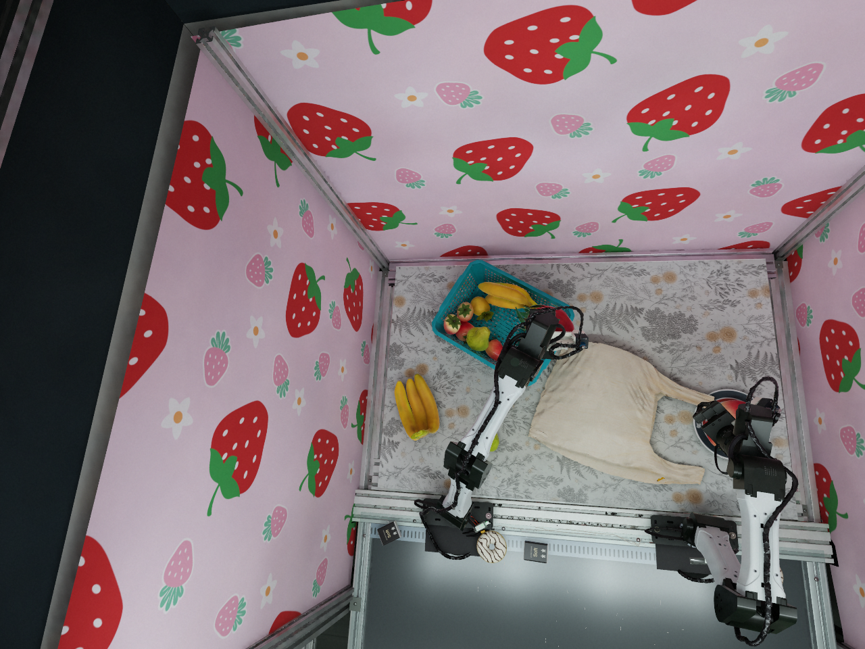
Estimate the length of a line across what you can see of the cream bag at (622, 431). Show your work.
Real span ≈ 32.5 cm
Endpoints: (607, 473), (649, 362)
Apparent span = √((649 − 607)² + (473 − 362)²) = 119 px
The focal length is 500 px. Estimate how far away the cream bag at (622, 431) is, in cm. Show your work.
Distance = focal length × real span ÷ apparent span = 500 × 32.5 ÷ 119 = 136.6 cm
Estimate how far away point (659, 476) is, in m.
1.322
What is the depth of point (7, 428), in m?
0.553
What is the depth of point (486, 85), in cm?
89.4
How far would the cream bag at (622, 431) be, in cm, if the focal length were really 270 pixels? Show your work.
Distance = focal length × real span ÷ apparent span = 270 × 32.5 ÷ 119 = 73.7 cm
